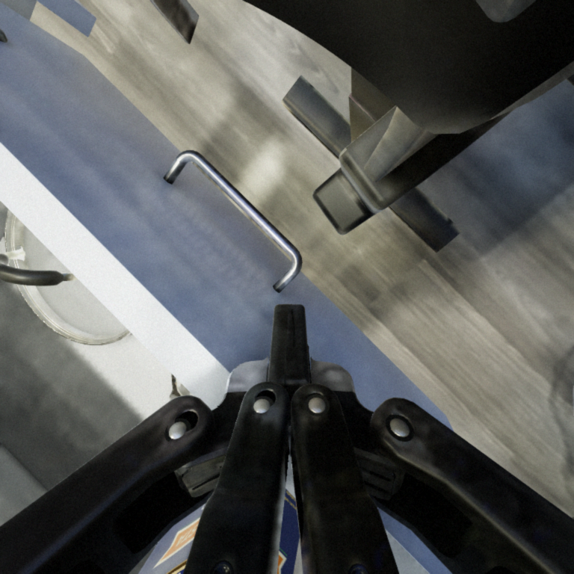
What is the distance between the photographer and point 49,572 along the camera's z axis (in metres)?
0.04

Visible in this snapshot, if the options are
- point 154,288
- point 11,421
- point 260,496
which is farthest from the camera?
point 11,421

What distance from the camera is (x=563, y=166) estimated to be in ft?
2.31

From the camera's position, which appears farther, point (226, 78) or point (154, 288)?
point (226, 78)

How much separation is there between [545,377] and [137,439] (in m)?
1.16

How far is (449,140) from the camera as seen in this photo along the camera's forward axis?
0.220 ft

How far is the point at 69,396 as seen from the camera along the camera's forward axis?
1.023ft

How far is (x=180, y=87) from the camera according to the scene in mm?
889

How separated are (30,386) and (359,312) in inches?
32.01

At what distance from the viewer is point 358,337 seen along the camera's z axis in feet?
0.75

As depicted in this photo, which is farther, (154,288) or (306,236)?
(306,236)

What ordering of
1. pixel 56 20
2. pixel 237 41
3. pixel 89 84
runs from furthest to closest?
pixel 56 20, pixel 237 41, pixel 89 84

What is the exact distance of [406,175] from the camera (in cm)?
7.1

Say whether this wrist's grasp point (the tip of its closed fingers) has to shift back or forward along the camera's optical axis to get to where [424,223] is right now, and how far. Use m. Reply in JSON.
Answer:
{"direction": "forward", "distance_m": 0.638}

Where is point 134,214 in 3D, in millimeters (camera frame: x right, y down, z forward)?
(-67, -32, 118)

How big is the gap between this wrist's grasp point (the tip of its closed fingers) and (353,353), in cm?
9.8

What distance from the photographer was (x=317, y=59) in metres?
0.78

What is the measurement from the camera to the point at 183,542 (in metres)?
0.16

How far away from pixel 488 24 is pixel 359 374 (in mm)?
173

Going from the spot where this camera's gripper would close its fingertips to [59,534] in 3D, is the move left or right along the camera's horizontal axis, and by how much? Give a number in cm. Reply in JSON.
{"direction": "left", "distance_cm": 3.8}

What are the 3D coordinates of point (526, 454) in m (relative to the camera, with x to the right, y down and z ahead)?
(0.794, 0.554, 0.887)

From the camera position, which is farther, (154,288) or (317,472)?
(154,288)

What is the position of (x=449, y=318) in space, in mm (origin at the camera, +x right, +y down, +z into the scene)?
(517, 99, 851)

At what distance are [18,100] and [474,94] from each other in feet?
0.58

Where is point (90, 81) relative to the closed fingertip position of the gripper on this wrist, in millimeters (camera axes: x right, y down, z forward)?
(-156, -176, 101)

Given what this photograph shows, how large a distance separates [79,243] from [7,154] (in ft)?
0.13

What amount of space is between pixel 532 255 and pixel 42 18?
1796 millimetres
